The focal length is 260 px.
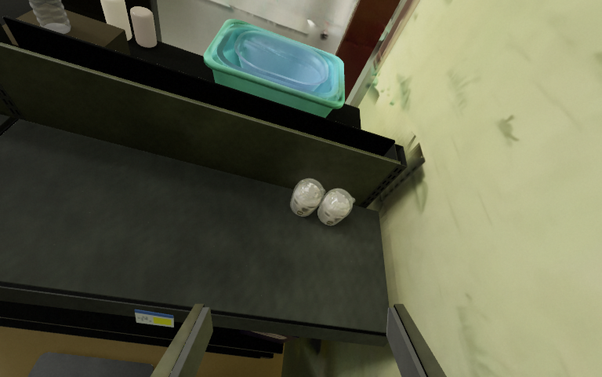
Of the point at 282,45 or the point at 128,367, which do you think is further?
the point at 128,367

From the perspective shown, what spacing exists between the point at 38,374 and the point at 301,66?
168.2 cm

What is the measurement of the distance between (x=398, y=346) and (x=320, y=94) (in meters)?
0.643

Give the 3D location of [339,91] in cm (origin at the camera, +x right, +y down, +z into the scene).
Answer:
(10.8, -26.9, 71.2)

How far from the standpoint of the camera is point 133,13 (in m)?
0.750

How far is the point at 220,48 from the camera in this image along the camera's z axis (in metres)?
0.652

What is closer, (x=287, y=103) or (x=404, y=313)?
(x=404, y=313)

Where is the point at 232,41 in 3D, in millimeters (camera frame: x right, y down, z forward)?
(-193, -415, 721)

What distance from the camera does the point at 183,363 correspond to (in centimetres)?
9.0

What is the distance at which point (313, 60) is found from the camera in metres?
0.787

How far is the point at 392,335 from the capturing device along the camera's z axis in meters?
0.110

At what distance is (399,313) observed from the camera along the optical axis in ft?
0.362

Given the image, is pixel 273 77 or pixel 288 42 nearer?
pixel 273 77

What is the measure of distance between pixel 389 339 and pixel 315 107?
2.114ft

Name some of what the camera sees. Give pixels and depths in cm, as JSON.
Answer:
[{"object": "blue basin", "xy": [282, 66], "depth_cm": 81.2}, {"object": "dome lid tub", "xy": [324, 212], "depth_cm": 62.0}, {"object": "teal-green basket", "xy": [226, 51], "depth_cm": 67.9}, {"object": "pinkish-white cylinder", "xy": [148, 35], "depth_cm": 80.1}]

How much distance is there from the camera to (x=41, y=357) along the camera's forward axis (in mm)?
1145

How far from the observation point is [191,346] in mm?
96

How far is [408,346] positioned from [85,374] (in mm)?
1663
